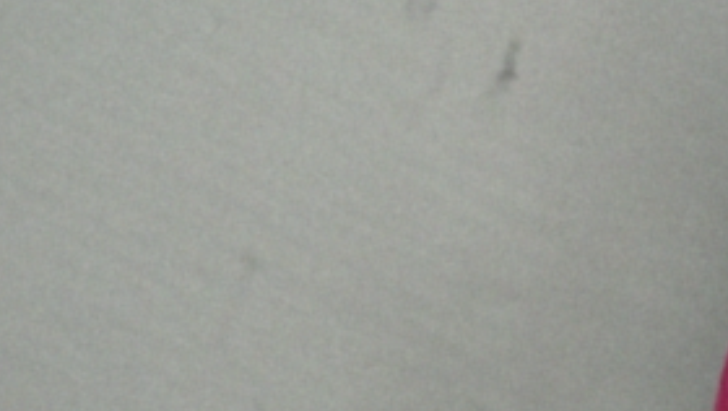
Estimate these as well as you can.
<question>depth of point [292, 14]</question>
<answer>Roughly 264 millimeters.</answer>
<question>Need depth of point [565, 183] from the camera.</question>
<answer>Roughly 259 millimeters.</answer>
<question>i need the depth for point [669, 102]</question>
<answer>Roughly 256 millimeters.</answer>
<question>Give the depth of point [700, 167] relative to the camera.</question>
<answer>Roughly 256 millimeters.</answer>
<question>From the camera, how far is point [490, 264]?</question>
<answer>Roughly 261 millimeters.</answer>
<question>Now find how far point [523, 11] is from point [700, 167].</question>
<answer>Roughly 33 millimeters.</answer>
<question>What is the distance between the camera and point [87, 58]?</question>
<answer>Roughly 269 millimeters.</answer>
